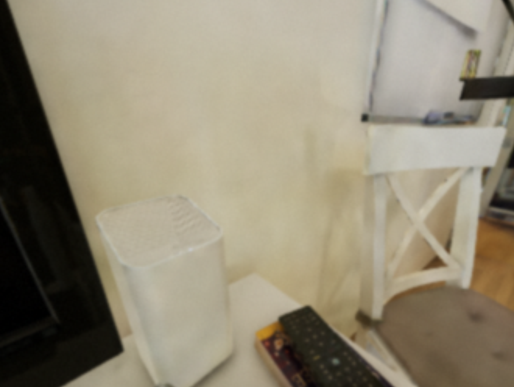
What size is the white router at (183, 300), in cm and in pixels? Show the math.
Physical size ≈ 22.6 cm
Edges: (149, 199), (208, 372)
Size in pixels = sqrt((208 - 149)^2 + (372 - 199)^2) = 183 px
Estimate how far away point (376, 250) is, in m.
0.55
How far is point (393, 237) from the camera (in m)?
1.09
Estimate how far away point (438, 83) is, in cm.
88.2
